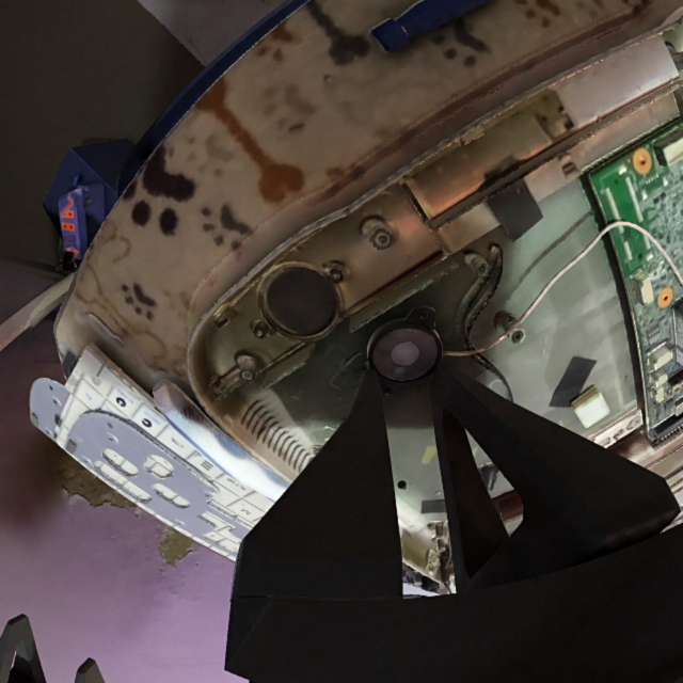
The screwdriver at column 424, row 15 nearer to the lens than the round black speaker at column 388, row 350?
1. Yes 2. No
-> 1
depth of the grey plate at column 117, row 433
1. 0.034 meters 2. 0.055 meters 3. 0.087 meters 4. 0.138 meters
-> 4
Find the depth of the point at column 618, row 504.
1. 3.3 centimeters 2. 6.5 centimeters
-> 1
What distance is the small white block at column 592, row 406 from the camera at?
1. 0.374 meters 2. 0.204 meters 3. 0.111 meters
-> 3
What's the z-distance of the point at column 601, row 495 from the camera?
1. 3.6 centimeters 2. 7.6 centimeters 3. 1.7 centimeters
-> 1
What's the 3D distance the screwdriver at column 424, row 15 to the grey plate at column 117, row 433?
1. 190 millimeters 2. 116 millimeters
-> 1
